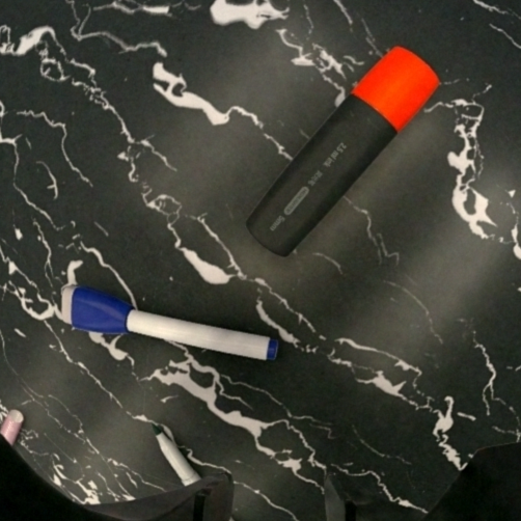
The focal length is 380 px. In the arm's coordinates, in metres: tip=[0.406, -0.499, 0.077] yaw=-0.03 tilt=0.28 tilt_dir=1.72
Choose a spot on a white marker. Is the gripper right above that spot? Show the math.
White marker: at (242, 348)
Spot straight below the gripper: (293, 396)
Offset right in the picture ≈ -0.022 m
Offset up in the picture ≈ 0.028 m
Picture right, in the arm's axes = (cos(yaw), sin(yaw)) = (cos(-0.03), sin(-0.03)) = (1.000, -0.030)
Picture up, in the arm's axes = (-sin(yaw), cos(yaw)) = (0.030, 1.000)
Move = offset right × picture right + offset up × picture up = -0.022 × (1.000, -0.030) + 0.028 × (0.030, 1.000) = (-0.021, 0.029) m
New position = tip + move = (0.406, -0.499) + (-0.021, 0.029) = (0.385, -0.470) m
Length of the move = √((-0.021)² + 0.029²) = 0.036 m
Lined up (within 0.02 m)? 0.036 ≥ 0.02, so no
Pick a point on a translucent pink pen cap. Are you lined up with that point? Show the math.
Translucent pink pen cap: at (10, 426)
Spot straight below the gripper: (293, 396)
Offset right in the picture ≈ -0.185 m
Offset up in the picture ≈ -0.041 m
Picture right, in the arm's axes = (cos(yaw), sin(yaw)) = (cos(-0.03), sin(-0.03)) = (1.000, -0.030)
Picture up, in the arm's axes = (-sin(yaw), cos(yaw)) = (0.030, 1.000)
Move = offset right × picture right + offset up × picture up = -0.185 × (1.000, -0.030) + (-0.041) × (0.030, 1.000) = (-0.186, -0.035) m
New position = tip + move = (0.406, -0.499) + (-0.186, -0.035) = (0.220, -0.534) m
Length of the move = √((-0.186)² + (-0.035)²) = 0.189 m
Lined up (within 0.02 m)? 0.189 ≥ 0.02, so no
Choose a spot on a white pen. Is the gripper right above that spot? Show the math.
White pen: at (168, 448)
Spot straight below the gripper: (293, 396)
Offset right in the picture ≈ -0.066 m
Offset up in the picture ≈ -0.033 m
Picture right, in the arm's axes = (cos(yaw), sin(yaw)) = (cos(-0.03), sin(-0.03)) = (1.000, -0.030)
Picture up, in the arm's axes = (-sin(yaw), cos(yaw)) = (0.030, 1.000)
Move = offset right × picture right + offset up × picture up = -0.066 × (1.000, -0.030) + (-0.033) × (0.030, 1.000) = (-0.067, -0.031) m
New position = tip + move = (0.406, -0.499) + (-0.067, -0.031) = (0.339, -0.530) m
Length of the move = √((-0.067)² + (-0.031)²) = 0.074 m
Lined up (within 0.02 m)? 0.074 ≥ 0.02, so no
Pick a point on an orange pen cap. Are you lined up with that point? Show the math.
Orange pen cap: at (386, 83)
Spot straight below the gripper: (293, 396)
Offset right in the picture ≈ 0.040 m
Offset up in the picture ≈ 0.142 m
Picture right, in the arm's axes = (cos(yaw), sin(yaw)) = (cos(-0.03), sin(-0.03)) = (1.000, -0.030)
Picture up, in the arm's axes = (-sin(yaw), cos(yaw)) = (0.030, 1.000)
Move = offset right × picture right + offset up × picture up = 0.040 × (1.000, -0.030) + 0.142 × (0.030, 1.000) = (0.044, 0.141) m
New position = tip + move = (0.406, -0.499) + (0.044, 0.141) = (0.450, -0.358) m
Length of the move = √(0.044² + 0.141²) = 0.148 m
Lined up (within 0.02 m)? 0.148 ≥ 0.02, so no
